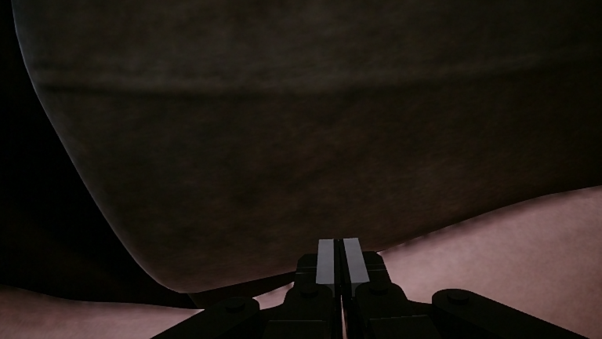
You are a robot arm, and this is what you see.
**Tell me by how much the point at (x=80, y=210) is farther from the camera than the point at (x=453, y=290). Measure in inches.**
4.0 in

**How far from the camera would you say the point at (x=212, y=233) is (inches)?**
7.4 in

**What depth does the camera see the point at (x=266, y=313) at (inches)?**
4.5 in

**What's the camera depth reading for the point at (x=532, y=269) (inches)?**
7.9 in

